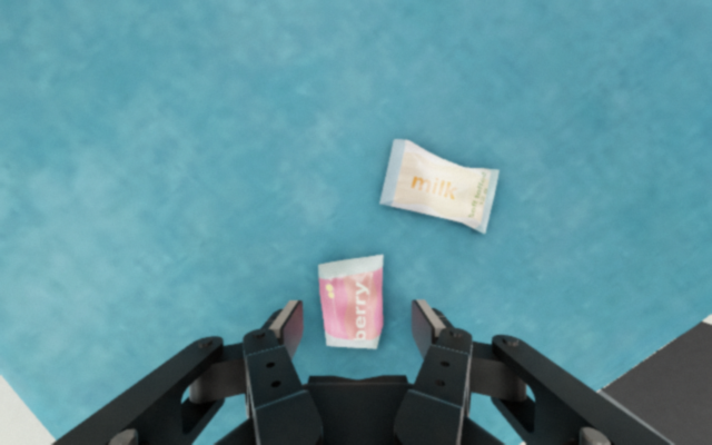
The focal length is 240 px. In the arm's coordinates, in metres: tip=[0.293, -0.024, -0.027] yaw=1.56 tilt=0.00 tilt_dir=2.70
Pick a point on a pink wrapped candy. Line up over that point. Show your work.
Pink wrapped candy: pixel (349, 306)
Where the gripper would land: (357, 309)
Error right in the picture ≈ -0.004 m
Error up in the picture ≈ 0.002 m
Picture right, in the arm's axes = (cos(yaw), sin(yaw)) = (cos(1.56), sin(1.56)) = (0.011, 1.000)
Picture up, in the arm's axes = (-sin(yaw), cos(yaw)) = (-1.000, 0.011)
Move = error right * picture right + error up * picture up = -0.004 * (0.011, 1.000) + 0.002 * (-1.000, 0.011) = (-0.002, -0.004) m
Target = tip + move = (0.293, -0.024) + (-0.002, -0.004) = (0.291, -0.028) m
Distance to move = sqrt((-0.002)^2 + (-0.004)^2) = 0.004 m
Lined up before moving (within 0.02 m)? 0.004 < 0.02, so yes
